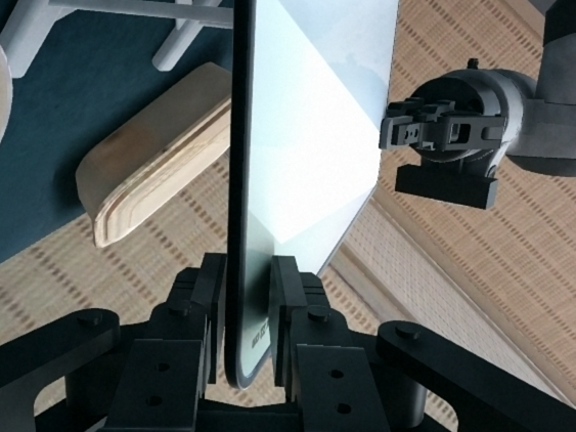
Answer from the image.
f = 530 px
Horizontal alignment with the beige lidded food box at pixel (156, 131) requires moving which way, left or right?
Left, as far as I can tell.
Up or down relative to the camera picture to get the arm pointing at the beige lidded food box at pixel (156, 131)?
Up, toward the beige lidded food box at pixel (156, 131).
Where along the depth axis is the beige lidded food box at pixel (156, 131), counting from the camera, in mm?
Maybe 396 mm.
